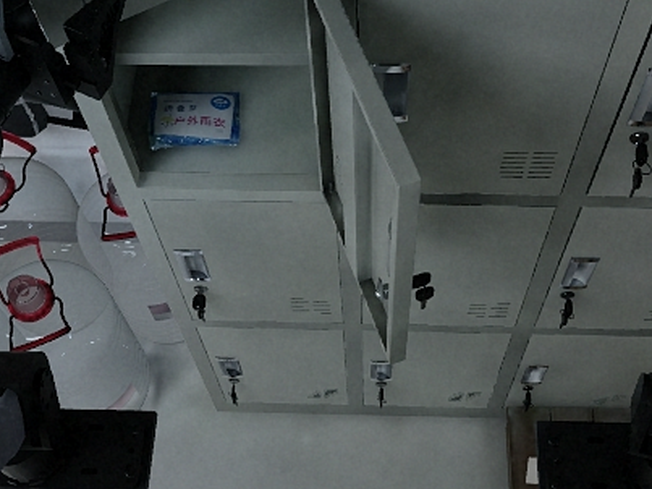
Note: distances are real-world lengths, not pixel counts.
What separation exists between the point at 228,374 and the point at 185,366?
1.004 feet

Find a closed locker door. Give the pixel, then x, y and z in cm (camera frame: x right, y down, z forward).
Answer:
[469, 89], at (15.8, -17.0, 105.9)

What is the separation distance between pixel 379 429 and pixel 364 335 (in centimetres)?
46.9

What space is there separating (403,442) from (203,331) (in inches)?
23.75

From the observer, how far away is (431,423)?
6.952ft

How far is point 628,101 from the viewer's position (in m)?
1.063

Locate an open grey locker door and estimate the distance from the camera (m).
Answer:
(364,175), 0.984 m

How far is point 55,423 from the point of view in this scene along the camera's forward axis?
825 millimetres

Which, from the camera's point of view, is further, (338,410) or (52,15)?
(338,410)

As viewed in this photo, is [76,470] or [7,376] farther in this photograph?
[76,470]

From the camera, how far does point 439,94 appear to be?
106.9 centimetres

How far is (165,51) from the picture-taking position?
1.120 metres

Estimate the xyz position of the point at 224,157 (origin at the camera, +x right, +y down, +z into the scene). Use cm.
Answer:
(-13.6, -11.6, 129.8)

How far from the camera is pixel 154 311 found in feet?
6.626

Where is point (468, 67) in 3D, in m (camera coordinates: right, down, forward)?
(0.151, -0.188, 1.023)

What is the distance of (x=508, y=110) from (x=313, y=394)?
106.2cm

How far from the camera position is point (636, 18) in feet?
3.093

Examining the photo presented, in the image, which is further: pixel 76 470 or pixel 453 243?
pixel 453 243

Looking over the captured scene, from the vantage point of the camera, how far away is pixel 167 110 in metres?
1.306
